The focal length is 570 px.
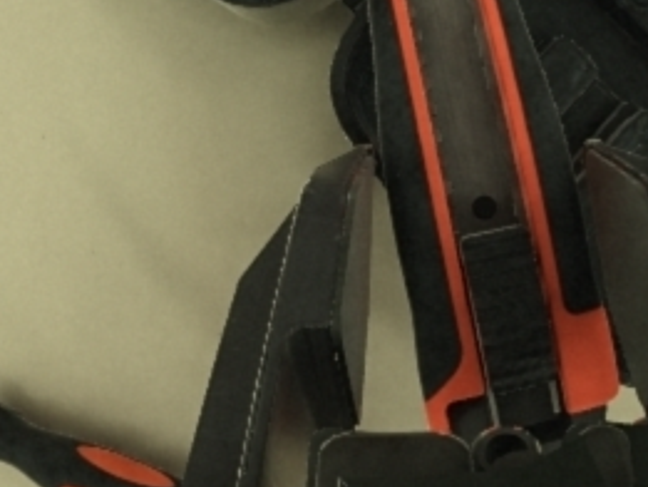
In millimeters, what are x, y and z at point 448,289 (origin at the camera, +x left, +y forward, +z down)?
(-22, 100, 8)

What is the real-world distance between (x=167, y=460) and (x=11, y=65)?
0.152 meters

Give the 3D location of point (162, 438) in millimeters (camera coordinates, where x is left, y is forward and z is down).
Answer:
(57, 190, 69)

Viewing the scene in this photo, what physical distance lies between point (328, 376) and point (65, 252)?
15.2 cm

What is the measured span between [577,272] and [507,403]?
0.097ft

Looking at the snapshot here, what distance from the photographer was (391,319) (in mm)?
173

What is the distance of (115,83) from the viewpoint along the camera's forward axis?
183 millimetres

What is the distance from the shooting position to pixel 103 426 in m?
0.194

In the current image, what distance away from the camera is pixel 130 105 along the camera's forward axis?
0.182 metres

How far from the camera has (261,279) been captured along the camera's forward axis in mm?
77

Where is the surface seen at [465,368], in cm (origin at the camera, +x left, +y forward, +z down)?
(-2.5, 10.0, 2.3)

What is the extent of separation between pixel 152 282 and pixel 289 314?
132 millimetres

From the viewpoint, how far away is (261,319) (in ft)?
0.236

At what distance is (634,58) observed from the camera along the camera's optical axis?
149mm

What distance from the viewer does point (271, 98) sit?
174mm

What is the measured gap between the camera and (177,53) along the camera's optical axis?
0.178m
